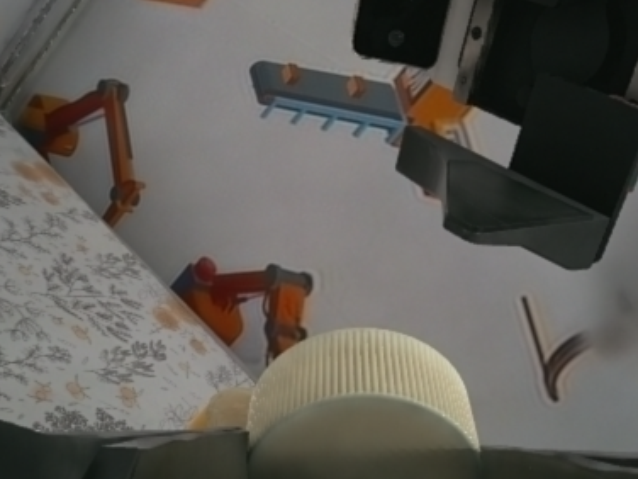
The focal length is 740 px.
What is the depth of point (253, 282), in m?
0.781
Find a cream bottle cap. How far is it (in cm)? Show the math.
Location: (352, 457)
Endpoints: (248, 448), (479, 448)
Size in the image = 479 − 248 = 231 px
True size ≈ 2.8 cm
Depth = focal length × true size / size in the image = 740 × 2.8 / 231 = 9.0 cm
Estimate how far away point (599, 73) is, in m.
0.285
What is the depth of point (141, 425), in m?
0.528
